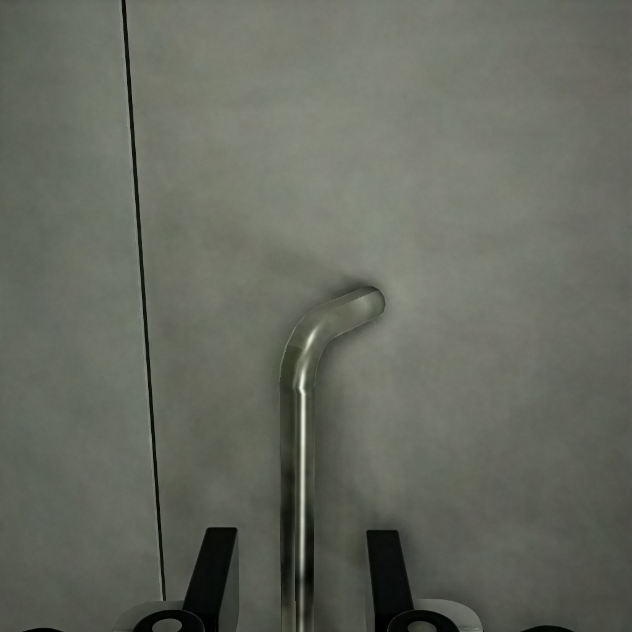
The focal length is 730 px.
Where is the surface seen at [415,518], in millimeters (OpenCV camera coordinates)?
(22, 45, 164)

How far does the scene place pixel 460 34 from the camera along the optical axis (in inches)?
5.16

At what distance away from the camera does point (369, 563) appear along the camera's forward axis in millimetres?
148

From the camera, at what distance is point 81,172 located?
0.202 meters

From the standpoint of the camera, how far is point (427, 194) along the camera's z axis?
0.143m

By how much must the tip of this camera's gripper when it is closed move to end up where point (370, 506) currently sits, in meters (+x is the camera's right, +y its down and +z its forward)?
(0.016, -0.013, 0.006)

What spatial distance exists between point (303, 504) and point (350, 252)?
0.053m

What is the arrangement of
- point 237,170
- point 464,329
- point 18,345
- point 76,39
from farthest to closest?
point 18,345
point 76,39
point 237,170
point 464,329

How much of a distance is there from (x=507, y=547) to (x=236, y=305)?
83 mm

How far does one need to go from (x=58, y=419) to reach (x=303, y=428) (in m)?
0.132

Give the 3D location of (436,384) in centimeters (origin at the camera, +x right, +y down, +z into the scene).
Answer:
(2.5, 1.4, 15.2)

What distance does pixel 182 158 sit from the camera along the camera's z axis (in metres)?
0.178

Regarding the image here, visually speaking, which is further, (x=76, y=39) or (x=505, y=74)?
(x=76, y=39)

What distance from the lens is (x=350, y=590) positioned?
0.595 feet

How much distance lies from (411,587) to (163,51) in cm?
13.9

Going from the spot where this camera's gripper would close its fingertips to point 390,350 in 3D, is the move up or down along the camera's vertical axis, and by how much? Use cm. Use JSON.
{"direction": "up", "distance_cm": 5.0}

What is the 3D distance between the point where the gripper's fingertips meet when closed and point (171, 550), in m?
0.070

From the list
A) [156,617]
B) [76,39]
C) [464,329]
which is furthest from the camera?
[76,39]

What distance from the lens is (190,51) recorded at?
168 millimetres

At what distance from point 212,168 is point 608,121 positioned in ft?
0.295

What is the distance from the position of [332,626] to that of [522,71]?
0.141m

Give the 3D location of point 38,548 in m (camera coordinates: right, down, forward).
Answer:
(-0.102, 0.086, 0.270)

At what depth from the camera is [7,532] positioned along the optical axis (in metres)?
0.281

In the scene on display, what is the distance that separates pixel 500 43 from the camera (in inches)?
5.02

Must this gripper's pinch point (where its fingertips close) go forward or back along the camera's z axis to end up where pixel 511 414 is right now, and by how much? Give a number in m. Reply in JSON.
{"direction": "back", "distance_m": 0.021}

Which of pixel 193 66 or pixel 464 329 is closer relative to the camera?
pixel 464 329

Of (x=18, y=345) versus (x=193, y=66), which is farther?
(x=18, y=345)
